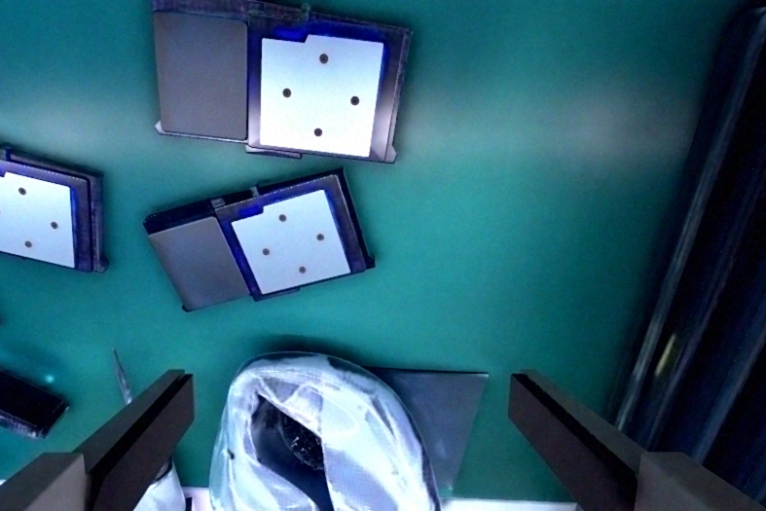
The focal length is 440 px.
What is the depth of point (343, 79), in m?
0.204
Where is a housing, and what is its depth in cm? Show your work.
Pixel: (303, 221)
Opposite edges: (163, 268), (358, 215)
Apparent span = sqrt((358 - 163)^2 + (268 - 215)^2) = 202 px
Real span: about 11.8 cm
Distance from the camera = focal length * real span / apparent span = 440 * 11.8 / 202 = 25.7 cm
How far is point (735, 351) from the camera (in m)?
0.187
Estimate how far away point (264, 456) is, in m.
0.313
